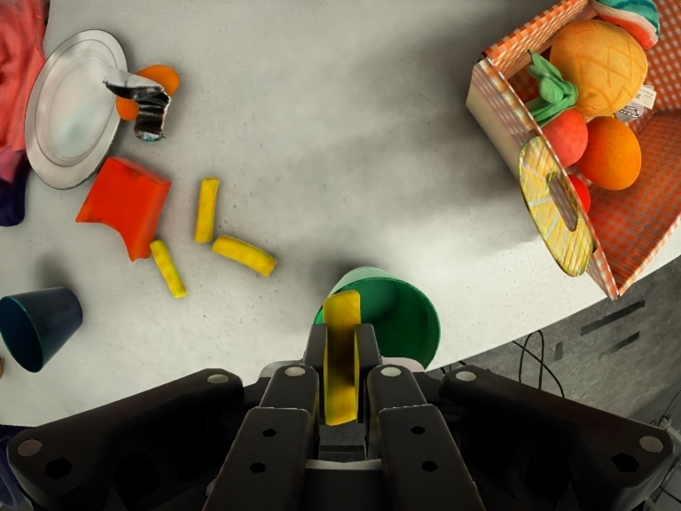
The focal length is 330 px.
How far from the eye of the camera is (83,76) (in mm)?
221

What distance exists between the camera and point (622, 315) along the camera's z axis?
1.22 meters

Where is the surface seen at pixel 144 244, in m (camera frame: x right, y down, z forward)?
(-0.162, -0.009, 0.241)

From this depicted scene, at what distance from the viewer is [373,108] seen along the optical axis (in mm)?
238

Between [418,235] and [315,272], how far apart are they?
0.292ft

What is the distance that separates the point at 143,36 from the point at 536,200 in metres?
0.34

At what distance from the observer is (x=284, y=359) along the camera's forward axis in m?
0.28

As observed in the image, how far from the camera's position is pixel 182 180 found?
0.25m

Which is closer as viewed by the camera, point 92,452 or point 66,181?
point 92,452

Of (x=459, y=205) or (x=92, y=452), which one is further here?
(x=459, y=205)

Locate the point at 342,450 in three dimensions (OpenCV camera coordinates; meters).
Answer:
(0.004, 0.317, 0.473)

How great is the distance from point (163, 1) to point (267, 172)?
206 mm

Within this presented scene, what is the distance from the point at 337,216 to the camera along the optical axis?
257 millimetres

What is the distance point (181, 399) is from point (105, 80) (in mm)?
234

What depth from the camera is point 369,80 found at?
23.3 cm

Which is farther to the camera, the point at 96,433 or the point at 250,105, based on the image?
the point at 250,105

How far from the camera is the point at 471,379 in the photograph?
70 mm
